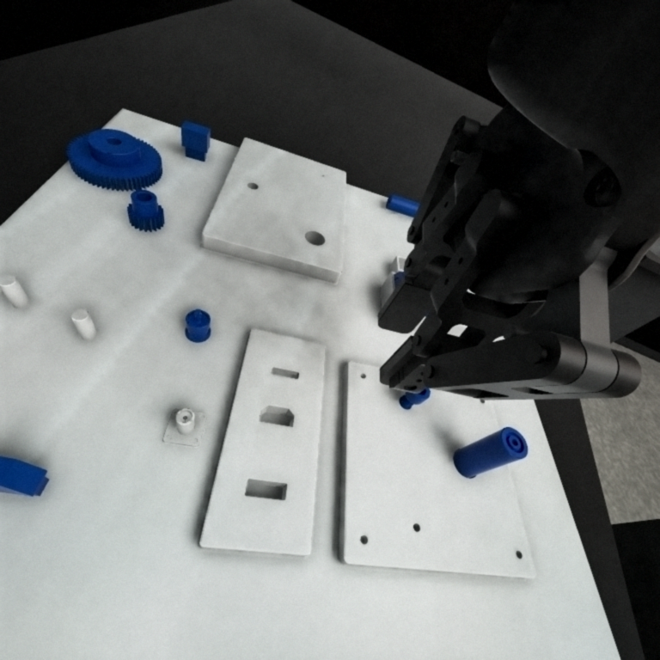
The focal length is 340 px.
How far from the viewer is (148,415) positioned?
0.17m

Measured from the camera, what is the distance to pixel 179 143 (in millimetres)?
311

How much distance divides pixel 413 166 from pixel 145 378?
1.396ft

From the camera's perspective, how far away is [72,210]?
9.06 inches

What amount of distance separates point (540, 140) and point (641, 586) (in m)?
0.48

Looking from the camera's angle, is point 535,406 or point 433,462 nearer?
point 433,462

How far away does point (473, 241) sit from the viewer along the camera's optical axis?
0.349ft

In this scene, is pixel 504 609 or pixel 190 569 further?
pixel 504 609

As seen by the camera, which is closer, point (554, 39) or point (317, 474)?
point (554, 39)

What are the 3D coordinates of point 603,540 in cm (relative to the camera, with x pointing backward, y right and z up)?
(-22.2, 18.0, -13.8)

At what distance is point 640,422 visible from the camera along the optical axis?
1.51m

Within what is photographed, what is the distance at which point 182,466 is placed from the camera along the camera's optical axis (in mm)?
164

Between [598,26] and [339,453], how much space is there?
186 mm

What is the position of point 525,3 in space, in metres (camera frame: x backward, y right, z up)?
(-0.075, 0.044, 0.073)

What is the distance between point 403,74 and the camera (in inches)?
27.04

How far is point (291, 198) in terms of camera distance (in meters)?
0.29

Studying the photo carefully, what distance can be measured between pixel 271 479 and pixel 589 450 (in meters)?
0.25
